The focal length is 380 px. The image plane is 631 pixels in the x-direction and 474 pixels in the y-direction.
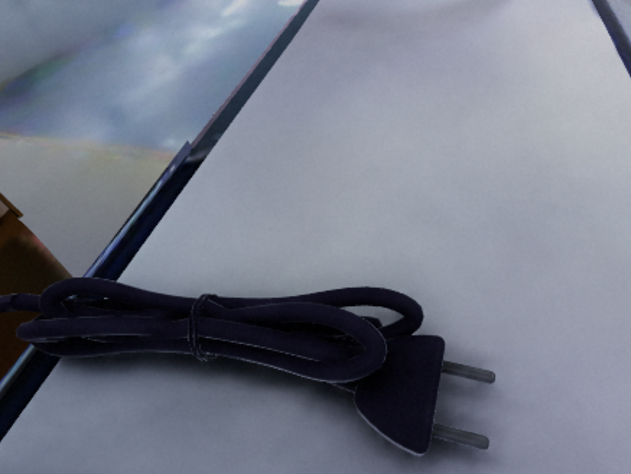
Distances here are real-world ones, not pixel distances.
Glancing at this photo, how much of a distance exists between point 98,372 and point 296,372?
0.076 metres

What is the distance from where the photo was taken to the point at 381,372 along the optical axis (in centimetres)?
10.9

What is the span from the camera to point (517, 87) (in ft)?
0.821

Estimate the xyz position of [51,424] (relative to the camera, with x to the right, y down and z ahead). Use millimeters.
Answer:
(-86, 62, 127)

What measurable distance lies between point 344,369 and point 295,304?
0.025 meters

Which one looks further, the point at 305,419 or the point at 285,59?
the point at 285,59

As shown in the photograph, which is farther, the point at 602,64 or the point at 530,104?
the point at 602,64

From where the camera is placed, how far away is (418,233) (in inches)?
6.68

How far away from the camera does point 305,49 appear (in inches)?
12.34

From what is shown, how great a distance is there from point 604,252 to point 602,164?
0.065m

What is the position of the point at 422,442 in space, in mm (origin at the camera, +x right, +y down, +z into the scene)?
(29, 56, 96)

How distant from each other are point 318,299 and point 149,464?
72mm

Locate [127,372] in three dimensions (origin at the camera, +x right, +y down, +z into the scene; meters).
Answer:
(-0.066, 0.049, 0.137)

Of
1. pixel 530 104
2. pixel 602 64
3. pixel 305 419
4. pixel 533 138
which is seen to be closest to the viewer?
pixel 305 419

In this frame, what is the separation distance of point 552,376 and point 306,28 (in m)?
0.327

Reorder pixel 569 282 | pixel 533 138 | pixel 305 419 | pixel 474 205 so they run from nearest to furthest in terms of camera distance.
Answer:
pixel 305 419 < pixel 569 282 < pixel 474 205 < pixel 533 138

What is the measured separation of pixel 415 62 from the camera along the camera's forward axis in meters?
0.285

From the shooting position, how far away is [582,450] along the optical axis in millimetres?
102

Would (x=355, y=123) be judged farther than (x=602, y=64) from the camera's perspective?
No

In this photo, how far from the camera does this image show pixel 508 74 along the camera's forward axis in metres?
0.263

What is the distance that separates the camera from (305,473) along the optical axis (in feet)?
0.353

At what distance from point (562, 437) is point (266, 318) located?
0.099 meters

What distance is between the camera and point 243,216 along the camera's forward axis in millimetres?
188
